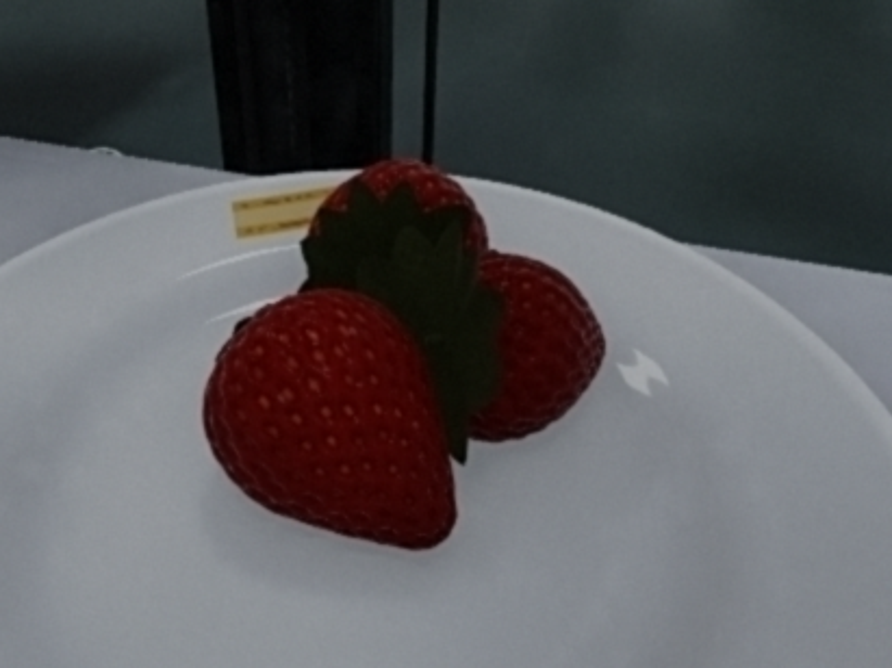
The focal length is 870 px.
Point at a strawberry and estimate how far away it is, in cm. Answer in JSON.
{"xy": [472, 311], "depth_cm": 12.0}
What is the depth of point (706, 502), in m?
0.12
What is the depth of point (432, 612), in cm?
11.1
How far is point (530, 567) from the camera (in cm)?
11.6
